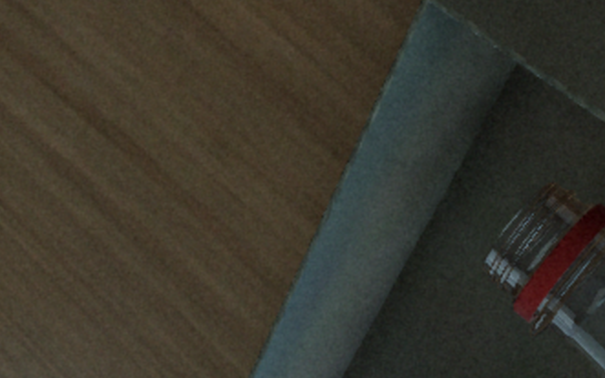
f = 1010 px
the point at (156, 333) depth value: 390mm
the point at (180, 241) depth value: 358mm
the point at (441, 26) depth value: 183mm
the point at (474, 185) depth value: 262mm
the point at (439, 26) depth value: 182mm
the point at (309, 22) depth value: 281mm
